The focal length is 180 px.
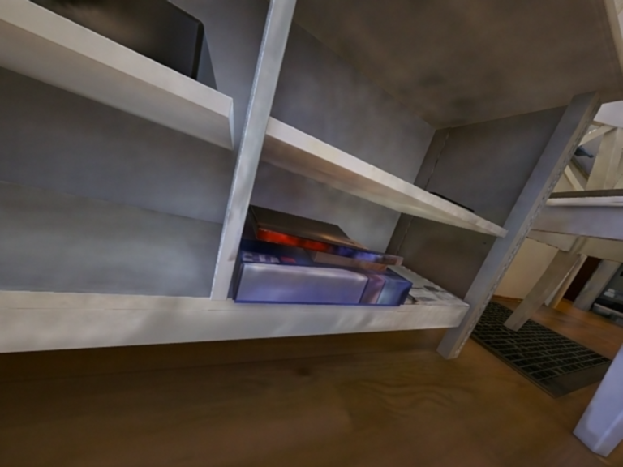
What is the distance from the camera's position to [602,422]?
318 mm

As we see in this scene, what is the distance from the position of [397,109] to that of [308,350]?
0.669 m

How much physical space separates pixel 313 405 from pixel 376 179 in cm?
32.2

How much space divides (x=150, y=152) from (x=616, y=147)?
1415 millimetres

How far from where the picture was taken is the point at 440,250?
1.727ft

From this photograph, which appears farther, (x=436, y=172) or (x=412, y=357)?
(x=436, y=172)

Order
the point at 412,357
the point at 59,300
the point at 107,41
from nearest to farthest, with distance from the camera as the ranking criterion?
1. the point at 107,41
2. the point at 59,300
3. the point at 412,357

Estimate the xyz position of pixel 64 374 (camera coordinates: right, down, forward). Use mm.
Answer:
(-283, 162, 206)

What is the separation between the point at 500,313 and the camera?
0.954m

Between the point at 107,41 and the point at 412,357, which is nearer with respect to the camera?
the point at 107,41

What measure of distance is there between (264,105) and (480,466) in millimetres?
513

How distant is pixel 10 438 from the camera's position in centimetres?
15.7

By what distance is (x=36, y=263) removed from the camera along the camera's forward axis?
6.45 inches

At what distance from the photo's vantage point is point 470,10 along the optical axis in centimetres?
27.4

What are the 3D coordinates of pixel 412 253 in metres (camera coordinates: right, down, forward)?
(0.338, 0.066, 0.601)

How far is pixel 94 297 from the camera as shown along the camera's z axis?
0.502ft

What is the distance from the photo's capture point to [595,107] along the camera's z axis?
0.340m
